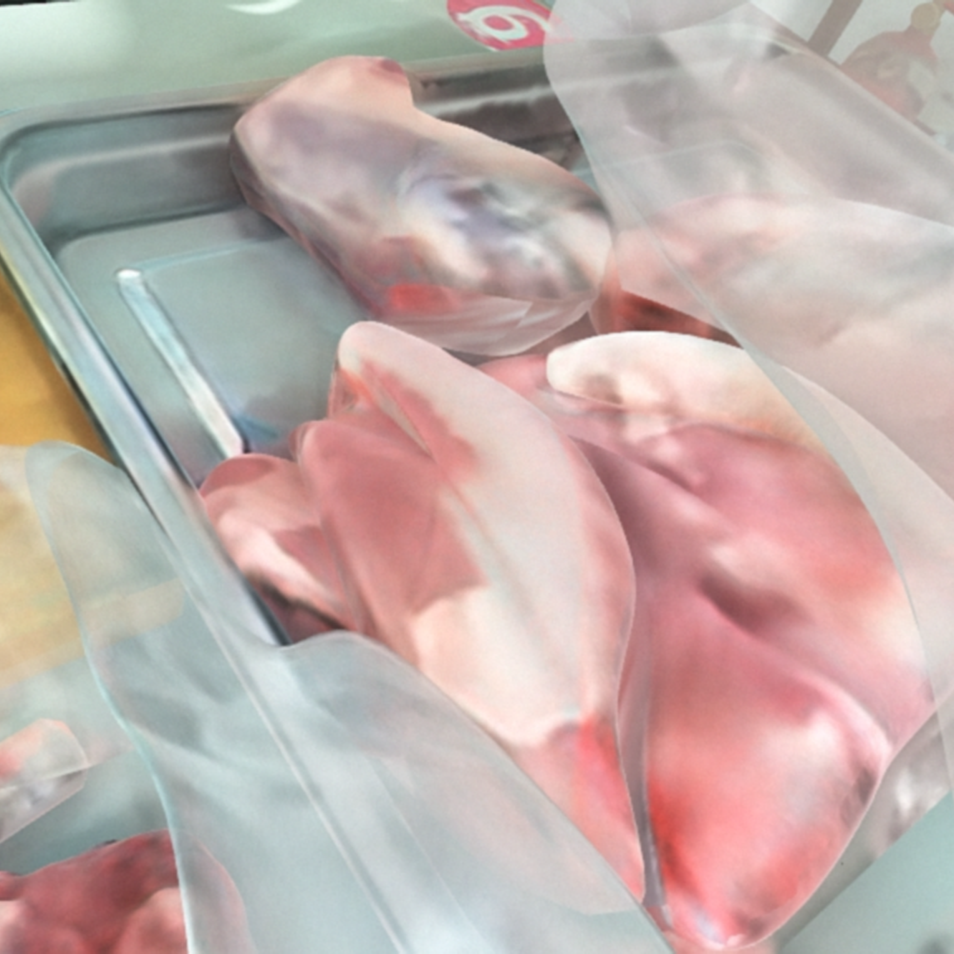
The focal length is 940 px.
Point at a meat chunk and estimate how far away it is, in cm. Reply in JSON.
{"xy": [449, 267], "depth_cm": 29.4}
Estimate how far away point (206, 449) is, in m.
0.28
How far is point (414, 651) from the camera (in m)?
0.19
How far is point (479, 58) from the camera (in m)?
0.40
